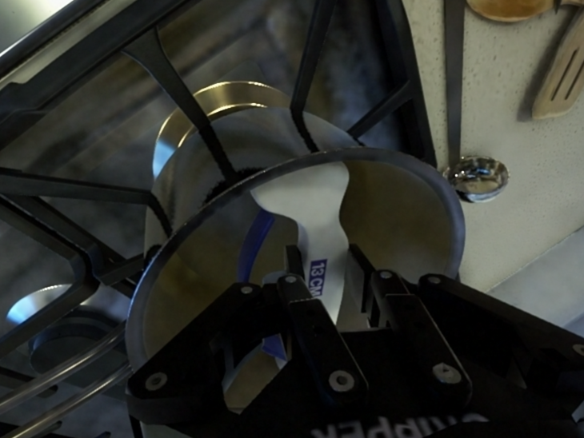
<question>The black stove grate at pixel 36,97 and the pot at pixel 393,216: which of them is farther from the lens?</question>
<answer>pot</answer>
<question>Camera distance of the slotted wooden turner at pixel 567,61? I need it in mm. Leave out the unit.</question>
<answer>298</answer>
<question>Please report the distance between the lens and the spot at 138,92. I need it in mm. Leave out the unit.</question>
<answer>220</answer>
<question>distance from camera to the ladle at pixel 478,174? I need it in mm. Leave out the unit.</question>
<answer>340</answer>
